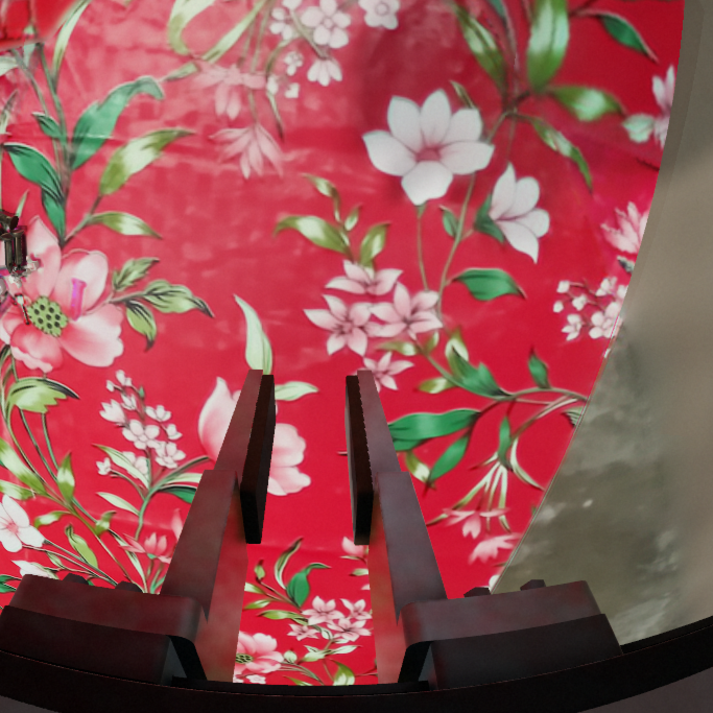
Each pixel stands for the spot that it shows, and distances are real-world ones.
- the spot at pixel <363, 505> to the spot at pixel <232, 632> straight line: 1.3in
- the spot at pixel <232, 632> z-depth: 3.0in
- true distance the spot at pixel <118, 619> to the spot at pixel <171, 648>: 0.3in
- the spot at pixel <363, 505> observed depth: 3.7in
- the spot at pixel <216, 666> range from camera: 2.4in
- range to the spot at pixel <406, 602>: 2.5in
- camera depth of the spot at pixel <118, 619>: 2.0in
